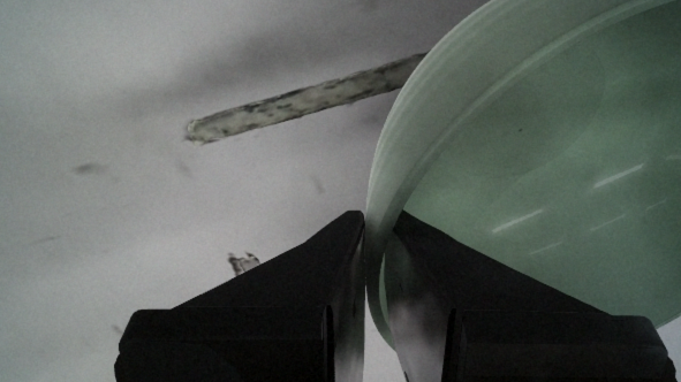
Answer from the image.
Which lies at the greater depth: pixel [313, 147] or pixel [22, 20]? Pixel [313, 147]
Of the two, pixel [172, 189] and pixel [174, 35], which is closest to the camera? Pixel [174, 35]
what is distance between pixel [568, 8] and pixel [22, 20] 14.8 centimeters
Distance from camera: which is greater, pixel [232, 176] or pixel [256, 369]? Pixel [232, 176]
